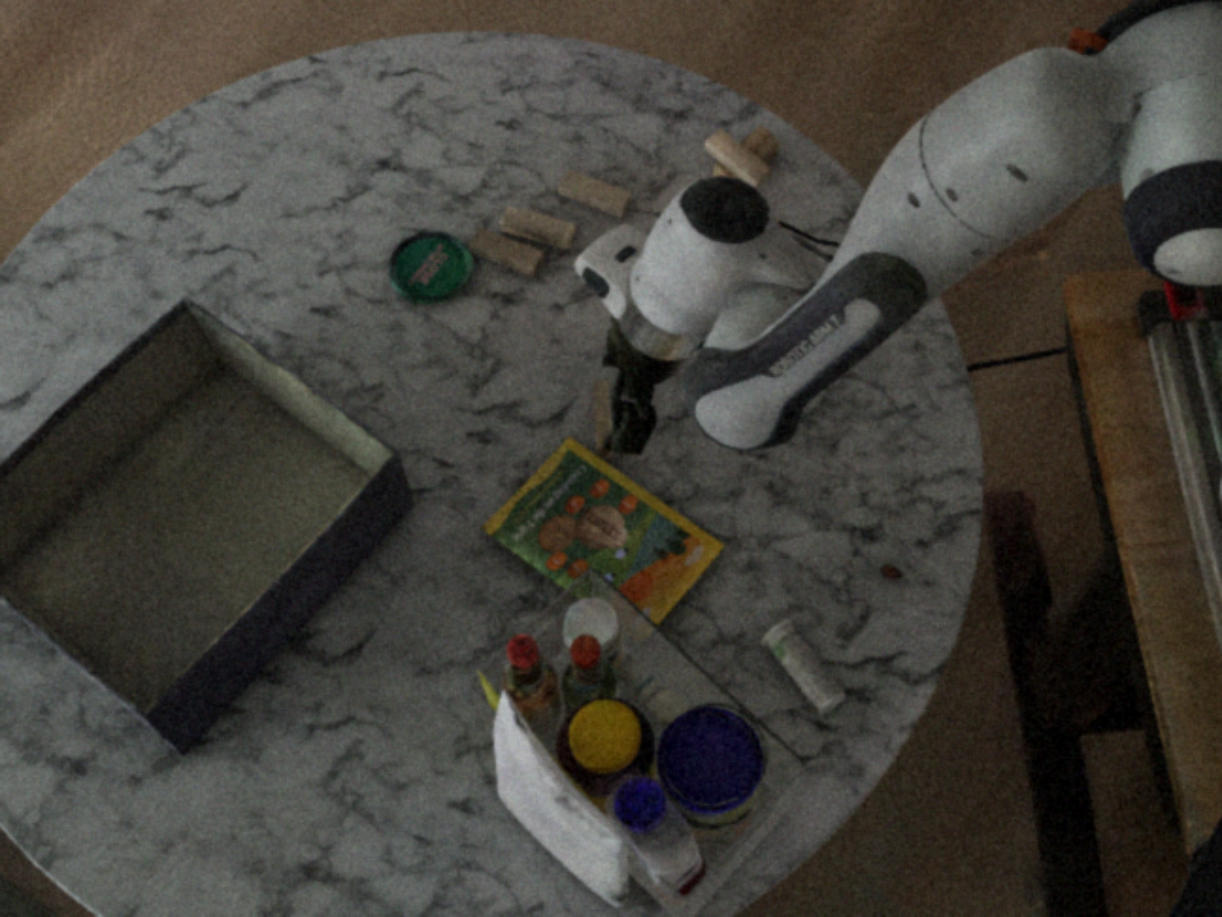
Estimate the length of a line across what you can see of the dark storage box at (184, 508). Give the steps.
Physical size ~ 32.4 cm
Edges: (56, 650), (303, 379)
Size in the image = sqrt((303 - 56)**2 + (650 - 379)**2) = 367 px
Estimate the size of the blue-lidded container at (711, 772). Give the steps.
Physical size ~ 8.6 cm
Edges: (656, 760), (763, 760)
Size in the image = 763 - 656 = 107 px
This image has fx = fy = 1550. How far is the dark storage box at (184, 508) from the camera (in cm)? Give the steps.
Depth = focal length * physical size / size in the image = 1550 * 32.4 / 367 = 136.8 cm
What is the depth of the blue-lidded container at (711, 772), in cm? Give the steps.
Depth = focal length * physical size / size in the image = 1550 * 8.6 / 107 = 124.6 cm
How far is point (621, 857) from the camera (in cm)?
116.4
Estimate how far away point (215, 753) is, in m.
1.371
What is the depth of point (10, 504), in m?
1.405
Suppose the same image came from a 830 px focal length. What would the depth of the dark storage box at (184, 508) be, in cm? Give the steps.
Depth = focal length * physical size / size in the image = 830 * 32.4 / 367 = 73.3 cm
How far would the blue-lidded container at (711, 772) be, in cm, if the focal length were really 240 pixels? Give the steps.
Depth = focal length * physical size / size in the image = 240 * 8.6 / 107 = 19.3 cm
